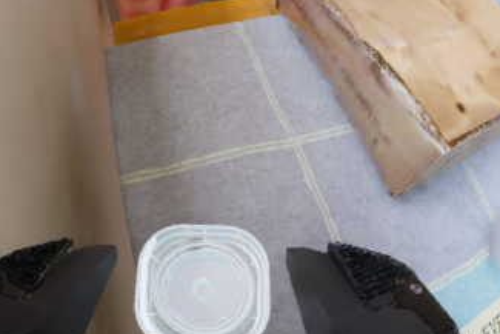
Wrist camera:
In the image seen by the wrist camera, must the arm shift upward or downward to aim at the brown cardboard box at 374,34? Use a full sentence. In the wrist camera image, pointing straight at the brown cardboard box requires the gripper to move up.
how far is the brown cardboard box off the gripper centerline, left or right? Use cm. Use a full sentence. The left/right displacement of the brown cardboard box relative to the tool tip is 17.1cm to the right.
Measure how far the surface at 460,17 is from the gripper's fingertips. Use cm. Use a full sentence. The surface at 460,17 is located 41.4cm from the end effector's fingertips.
